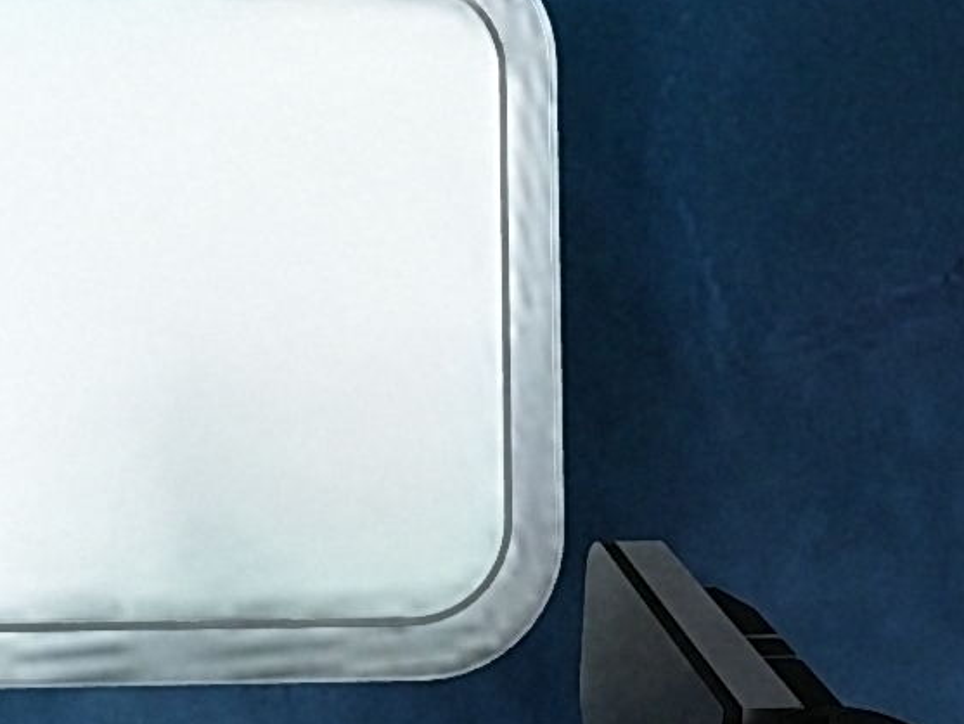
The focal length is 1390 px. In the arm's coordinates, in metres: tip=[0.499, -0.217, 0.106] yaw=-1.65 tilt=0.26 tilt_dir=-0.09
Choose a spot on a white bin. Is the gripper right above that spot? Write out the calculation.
White bin: at (255, 224)
Going straight down, the gripper lands at: (181, 506)
Error right in the picture ≈ 0.012 m
Error up in the picture ≈ 0.050 m
Picture right, in the arm's axes = (cos(yaw), sin(yaw)) = (cos(-1.65), sin(-1.65)) = (-0.079, -0.997)
Picture up, in the arm's axes = (-sin(yaw), cos(yaw)) = (0.997, -0.079)
Move = error right × picture right + error up × picture up = 0.012 × (-0.079, -0.997) + 0.050 × (0.997, -0.079) = (0.049, -0.016) m
New position = tip + move = (0.499, -0.217) + (0.049, -0.016) = (0.548, -0.233) m
Length of the move = √(0.049² + (-0.016)²) = 0.052 m
Lined up (within 0.02 m)? 0.052 ≥ 0.02, so no
